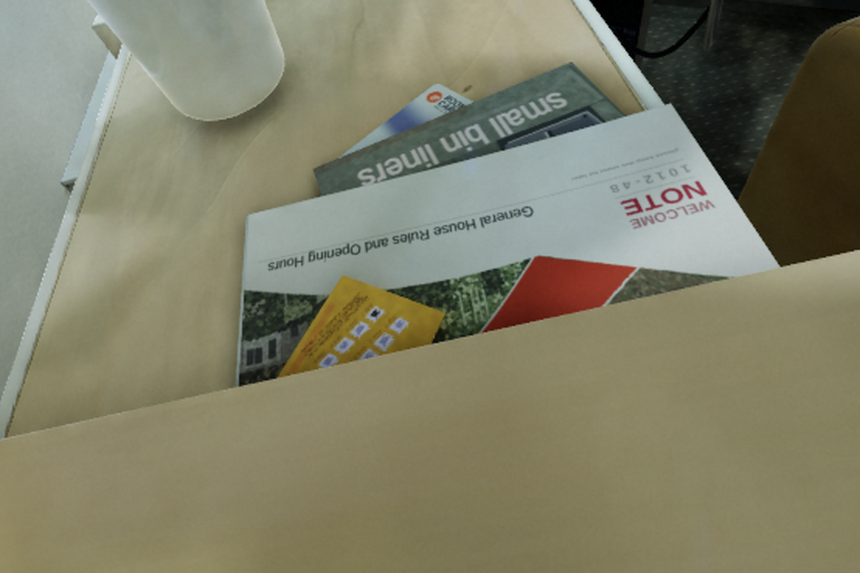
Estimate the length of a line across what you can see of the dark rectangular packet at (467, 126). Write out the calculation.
Physical size ≈ 15.8 cm
Edge pixels: (313, 170), (599, 89)
Apparent size = √((599 - 313)² + (170 - 89)²) = 297 px
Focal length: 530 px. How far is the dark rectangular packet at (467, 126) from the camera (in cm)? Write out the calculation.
Depth = focal length × physical size / apparent size = 530 × 15.8 / 297 = 28.2 cm
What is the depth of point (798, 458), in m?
0.14
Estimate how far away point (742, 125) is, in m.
1.11
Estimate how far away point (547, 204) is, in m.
0.24
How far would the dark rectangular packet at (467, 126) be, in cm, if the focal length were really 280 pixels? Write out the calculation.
Depth = focal length × physical size / apparent size = 280 × 15.8 / 297 = 14.9 cm
